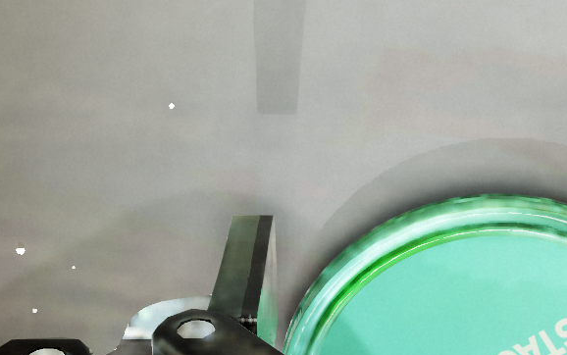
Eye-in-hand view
Work out how far point <48, 114> is from the camera's viewpoint. Measure in cm. Roughly is fine. Number only. 17
Camera distance of point <34, 345>, in cm? Roughly is fine. Number only. 11
How far away does point <126, 139> sit from the point where this was shot, in cm? Roughly is fine. Number only. 17
How long would a straight line from point <34, 345> to point <178, 319> be, in cm? Roughly is fine. Number only. 2
please estimate depth for point <265, 323>
Measure in cm. Roughly is fine. Number only. 14
Distance of point <46, 241> from the lens, in cm? Roughly is fine. Number only. 18
What distance is point <62, 126> from the camera at, in cm? Roughly is fine. Number only. 17
